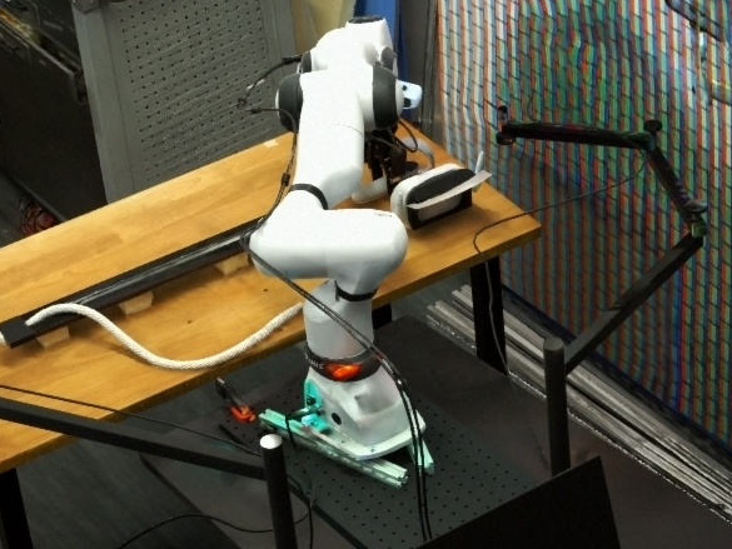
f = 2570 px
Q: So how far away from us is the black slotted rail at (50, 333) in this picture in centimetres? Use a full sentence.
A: Measured from the camera, the black slotted rail at (50, 333) is 468 cm away.
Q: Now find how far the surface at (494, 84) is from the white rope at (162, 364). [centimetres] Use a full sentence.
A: The 3D distance between the white rope at (162, 364) and the surface at (494, 84) comes to 120 cm.
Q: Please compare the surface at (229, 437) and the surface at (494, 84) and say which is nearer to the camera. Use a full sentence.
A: Out of the surface at (229, 437) and the surface at (494, 84), closest to the camera is the surface at (229, 437).
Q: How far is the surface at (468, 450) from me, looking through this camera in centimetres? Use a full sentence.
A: Looking through the camera, the surface at (468, 450) is about 432 cm away.
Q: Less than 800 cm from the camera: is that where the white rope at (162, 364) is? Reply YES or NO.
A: YES
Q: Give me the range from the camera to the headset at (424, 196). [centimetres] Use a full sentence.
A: From the lens, the headset at (424, 196) is about 481 cm away.
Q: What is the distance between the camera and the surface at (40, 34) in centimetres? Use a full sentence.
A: In camera coordinates, the surface at (40, 34) has a depth of 575 cm.
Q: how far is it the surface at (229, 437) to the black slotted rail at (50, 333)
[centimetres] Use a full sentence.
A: Taking depth into account, the surface at (229, 437) and the black slotted rail at (50, 333) are 45 cm apart.
